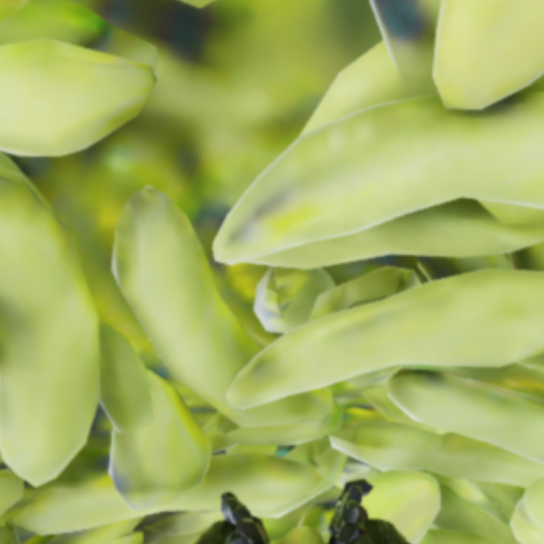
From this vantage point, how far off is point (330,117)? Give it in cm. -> 8.7 cm
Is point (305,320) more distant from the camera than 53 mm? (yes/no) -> yes
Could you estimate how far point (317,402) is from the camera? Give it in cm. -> 13.9 cm
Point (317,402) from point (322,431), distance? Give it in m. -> 0.016 m
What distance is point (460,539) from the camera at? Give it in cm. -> 15.5 cm
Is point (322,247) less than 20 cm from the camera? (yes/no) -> yes
